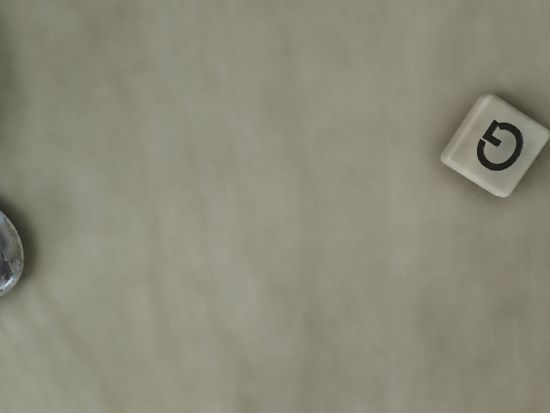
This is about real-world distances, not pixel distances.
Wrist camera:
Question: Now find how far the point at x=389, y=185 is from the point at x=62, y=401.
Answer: 0.101 m

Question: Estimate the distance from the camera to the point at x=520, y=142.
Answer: 0.150 m

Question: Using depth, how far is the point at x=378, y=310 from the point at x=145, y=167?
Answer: 0.071 m

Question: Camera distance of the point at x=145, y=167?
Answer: 0.141 m

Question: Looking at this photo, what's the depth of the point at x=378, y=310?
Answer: 0.156 m

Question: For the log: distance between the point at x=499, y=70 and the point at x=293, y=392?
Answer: 0.095 m

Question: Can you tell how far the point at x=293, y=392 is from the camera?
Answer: 0.156 m

